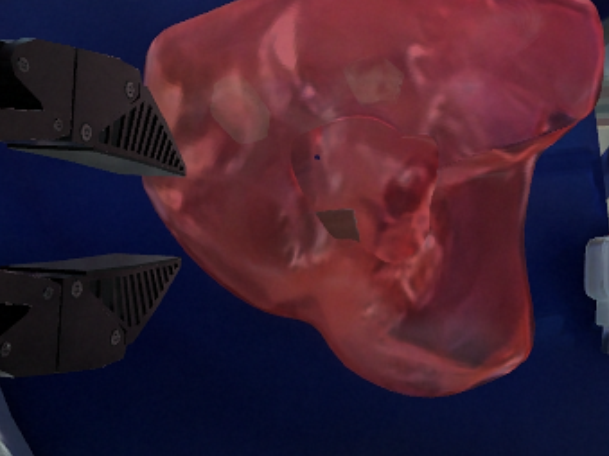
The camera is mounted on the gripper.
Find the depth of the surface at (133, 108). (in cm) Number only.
16.4
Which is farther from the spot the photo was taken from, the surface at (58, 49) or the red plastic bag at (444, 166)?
red plastic bag at (444, 166)
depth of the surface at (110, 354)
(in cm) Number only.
15.7
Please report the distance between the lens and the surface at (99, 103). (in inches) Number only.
5.6
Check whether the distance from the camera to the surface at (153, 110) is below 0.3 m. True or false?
True.
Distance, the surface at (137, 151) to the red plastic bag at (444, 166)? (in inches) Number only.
6.2
